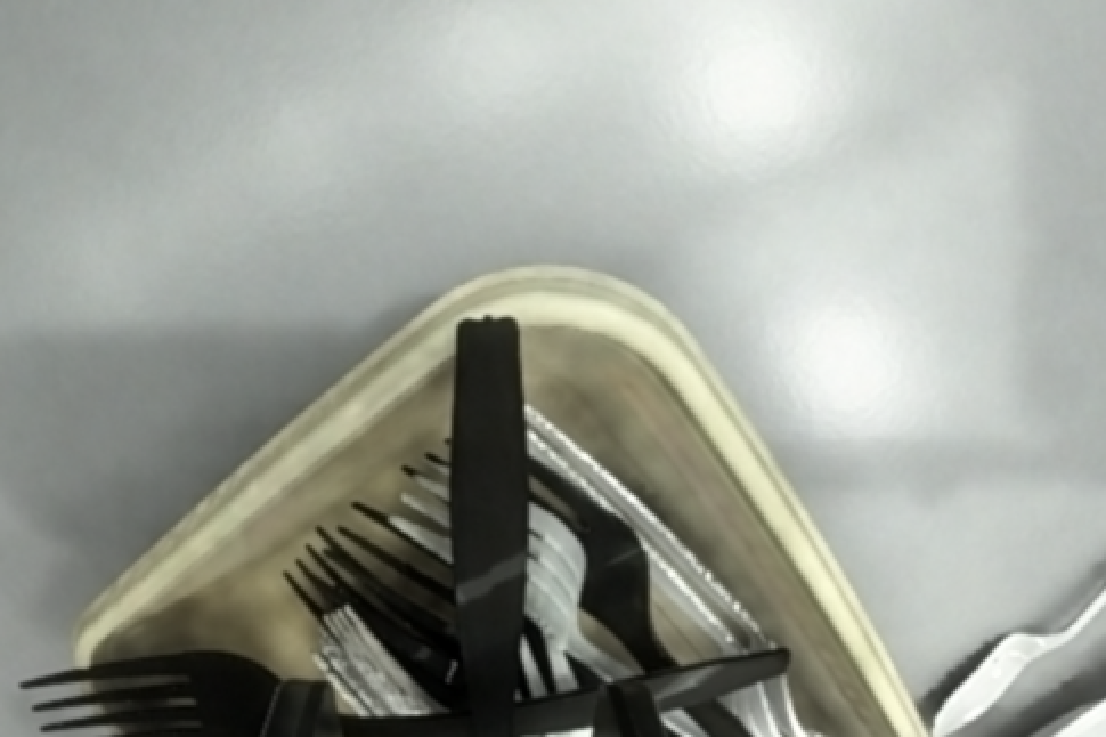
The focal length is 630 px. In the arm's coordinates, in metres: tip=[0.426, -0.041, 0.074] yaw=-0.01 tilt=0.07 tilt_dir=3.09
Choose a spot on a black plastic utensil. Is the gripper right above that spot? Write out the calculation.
Black plastic utensil: at (411, 646)
Spot straight below the gripper: (473, 645)
Offset right in the image ≈ -0.015 m
Offset up in the image ≈ -0.020 m
Image right, in the arm's axes = (cos(yaw), sin(yaw)) = (cos(-0.01), sin(-0.01)) = (1.000, -0.010)
Image up, in the arm's axes = (-sin(yaw), cos(yaw)) = (0.010, 1.000)
Move = offset right × image right + offset up × image up = -0.015 × (1.000, -0.010) + (-0.020) × (0.010, 1.000) = (-0.015, -0.020) m
Target = tip + move = (0.426, -0.041) + (-0.015, -0.020) = (0.411, -0.061) m
Distance to move = √((-0.015)² + (-0.020)²) = 0.025 m
Lined up (within 0.02 m)? 0.025 ≥ 0.02, so no
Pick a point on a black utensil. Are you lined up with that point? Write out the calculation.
Black utensil: at (628, 578)
Spot straight below the gripper: (473, 645)
Offset right in the image ≈ 0.033 m
Offset up in the image ≈ -0.010 m (as if seen from straight overhead; perspective puts the point's pixel above the landing spot)
Image right, in the arm's axes = (cos(yaw), sin(yaw)) = (cos(-0.01), sin(-0.01)) = (1.000, -0.010)
Image up, in the arm's axes = (-sin(yaw), cos(yaw)) = (0.010, 1.000)
Move = offset right × image right + offset up × image up = 0.033 × (1.000, -0.010) + (-0.010) × (0.010, 1.000) = (0.033, -0.010) m
Target = tip + move = (0.426, -0.041) + (0.033, -0.010) = (0.459, -0.051) m
Distance to move = √(0.033² + (-0.010)²) = 0.034 m
Lined up (within 0.02 m)? 0.034 ≥ 0.02, so no
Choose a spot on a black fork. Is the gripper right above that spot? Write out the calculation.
Black fork: at (493, 350)
Spot straight below the gripper: (473, 645)
Offset right in the image ≈ 0.003 m
Offset up in the image ≈ 0.053 m
Image right, in the arm's axes = (cos(yaw), sin(yaw)) = (cos(-0.01), sin(-0.01)) = (1.000, -0.010)
Image up, in the arm's axes = (-sin(yaw), cos(yaw)) = (0.010, 1.000)
Move = offset right × image right + offset up × image up = 0.003 × (1.000, -0.010) + 0.053 × (0.010, 1.000) = (0.004, 0.053) m
Target = tip + move = (0.426, -0.041) + (0.004, 0.053) = (0.430, 0.012) m
Distance to move = √(0.004² + 0.053²) = 0.053 m
Lined up (within 0.02 m)? 0.053 ≥ 0.02, so no
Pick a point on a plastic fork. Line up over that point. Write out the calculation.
Plastic fork: at (765, 642)
Spot straight below the gripper: (473, 645)
Offset right in the image ≈ 0.073 m
Offset up in the image ≈ -0.033 m
Image right, in the arm's axes = (cos(yaw), sin(yaw)) = (cos(-0.01), sin(-0.01)) = (1.000, -0.010)
Image up, in the arm's axes = (-sin(yaw), cos(yaw)) = (0.010, 1.000)
Move = offset right × image right + offset up × image up = 0.073 × (1.000, -0.010) + (-0.033) × (0.010, 1.000) = (0.073, -0.034) m
Target = tip + move = (0.426, -0.041) + (0.073, -0.034) = (0.499, -0.075) m
Distance to move = √(0.073² + (-0.034)²) = 0.081 m
Lined up before moving (within 0.02 m)? 0.081 ≥ 0.02, so no
